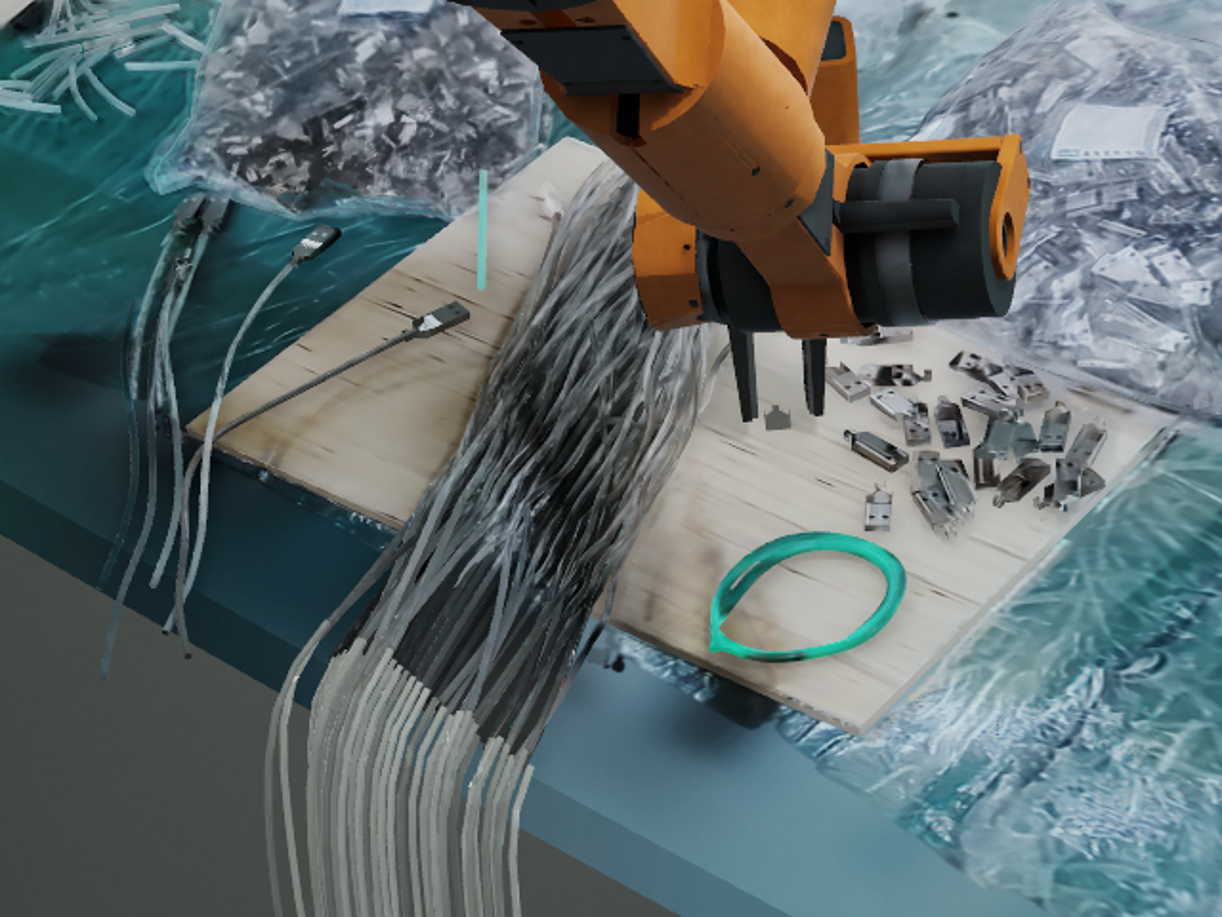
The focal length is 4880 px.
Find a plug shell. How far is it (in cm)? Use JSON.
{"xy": [959, 436], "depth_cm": 229.8}
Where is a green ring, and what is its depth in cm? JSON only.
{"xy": [890, 600], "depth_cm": 220.4}
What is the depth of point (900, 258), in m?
1.82
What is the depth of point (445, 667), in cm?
217.7
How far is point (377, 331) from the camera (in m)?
2.40
